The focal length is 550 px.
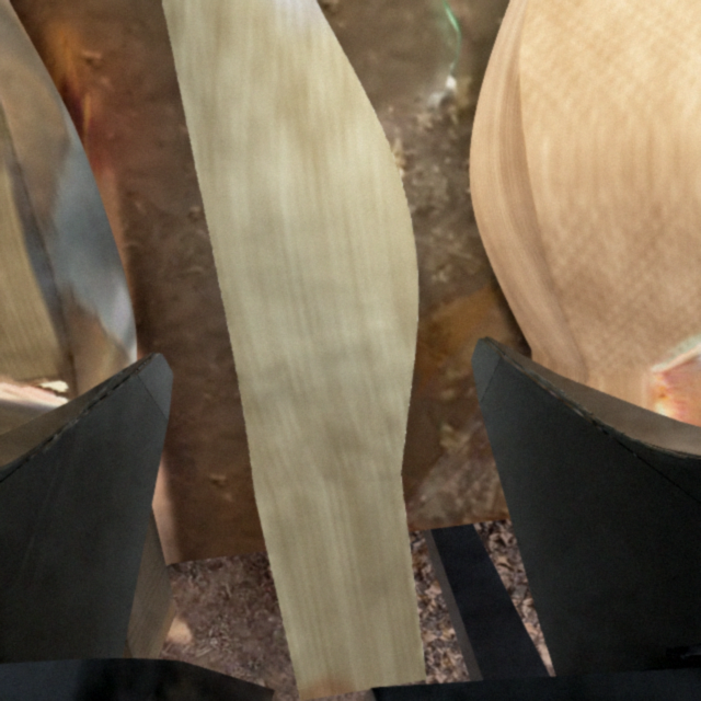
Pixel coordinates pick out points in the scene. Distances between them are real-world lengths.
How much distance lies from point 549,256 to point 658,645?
109 mm

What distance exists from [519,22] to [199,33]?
0.097m

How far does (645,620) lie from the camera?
79 mm

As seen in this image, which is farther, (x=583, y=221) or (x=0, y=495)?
(x=583, y=221)

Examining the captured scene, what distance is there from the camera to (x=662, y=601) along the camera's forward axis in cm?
7.4

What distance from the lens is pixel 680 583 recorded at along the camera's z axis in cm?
7.0

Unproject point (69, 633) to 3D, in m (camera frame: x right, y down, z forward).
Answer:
(-0.049, 0.049, 0.096)

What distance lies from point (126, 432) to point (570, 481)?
3.59 inches

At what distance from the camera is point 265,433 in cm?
19.0

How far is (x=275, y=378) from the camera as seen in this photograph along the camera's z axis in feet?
0.594

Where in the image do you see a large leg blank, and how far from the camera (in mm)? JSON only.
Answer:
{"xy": [317, 491], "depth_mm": 204}

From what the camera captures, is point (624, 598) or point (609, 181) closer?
point (624, 598)

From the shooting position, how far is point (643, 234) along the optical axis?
15.8cm

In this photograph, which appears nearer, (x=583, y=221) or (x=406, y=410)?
(x=583, y=221)

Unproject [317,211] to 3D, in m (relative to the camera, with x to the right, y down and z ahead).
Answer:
(-0.010, -0.042, 0.167)

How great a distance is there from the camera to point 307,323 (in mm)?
175

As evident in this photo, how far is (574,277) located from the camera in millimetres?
165

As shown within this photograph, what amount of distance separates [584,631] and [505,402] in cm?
4.9
